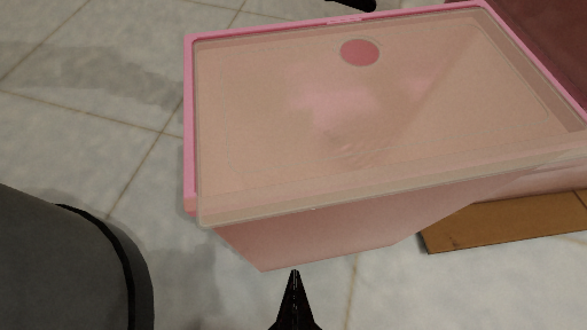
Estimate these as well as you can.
Work out whether the point at (77, 295) or the point at (569, 99) is the more distant one.
the point at (77, 295)
What's the camera depth reading for the pink plastic box at (399, 155) in centimetres?
11.9 cm
Checking: how far is the point at (48, 321) from my camera right now in centimetres?
17.1 cm
Depth reading at the point at (580, 199) in centimetres?
41.3 cm
I need to know which of the point at (51, 226) and the point at (16, 256) is farther from the camera.
the point at (51, 226)
How far off is the point at (9, 293) from whoever took this picture in centimetres?
15.5 cm
I want to know how far the point at (16, 256) is from the pink plastic box at (399, 155). Report lengths in centimetres.
24.4 cm
